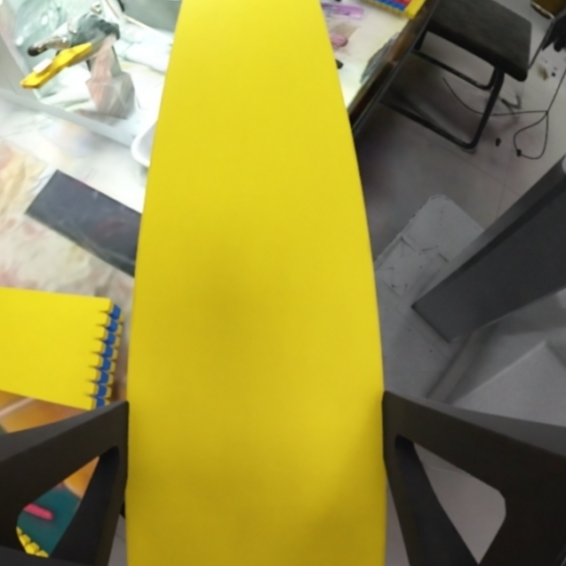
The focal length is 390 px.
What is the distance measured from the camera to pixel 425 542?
0.073 metres

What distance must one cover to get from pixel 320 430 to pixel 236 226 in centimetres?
6.8

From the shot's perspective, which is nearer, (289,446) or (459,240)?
(289,446)

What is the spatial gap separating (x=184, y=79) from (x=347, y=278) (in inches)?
4.28

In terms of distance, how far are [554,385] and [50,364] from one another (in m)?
0.733

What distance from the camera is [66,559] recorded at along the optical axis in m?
0.065

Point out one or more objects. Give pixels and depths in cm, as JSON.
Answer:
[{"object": "dark grey strip", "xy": [104, 225], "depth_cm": 29.8}]

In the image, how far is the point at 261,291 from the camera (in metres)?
0.118

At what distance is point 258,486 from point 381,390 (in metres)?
0.045

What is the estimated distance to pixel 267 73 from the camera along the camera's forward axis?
0.154 meters

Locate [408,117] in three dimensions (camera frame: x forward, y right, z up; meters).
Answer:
(1.337, 0.471, 0.618)

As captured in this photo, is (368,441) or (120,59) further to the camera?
(120,59)

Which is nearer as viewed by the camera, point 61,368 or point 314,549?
point 314,549

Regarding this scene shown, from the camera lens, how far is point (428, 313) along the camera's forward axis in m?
0.780

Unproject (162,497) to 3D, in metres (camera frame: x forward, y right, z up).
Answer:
(0.094, -0.033, -0.059)

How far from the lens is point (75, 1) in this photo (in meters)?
0.286

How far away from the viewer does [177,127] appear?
13.9 cm

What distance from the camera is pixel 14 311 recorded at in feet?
0.773
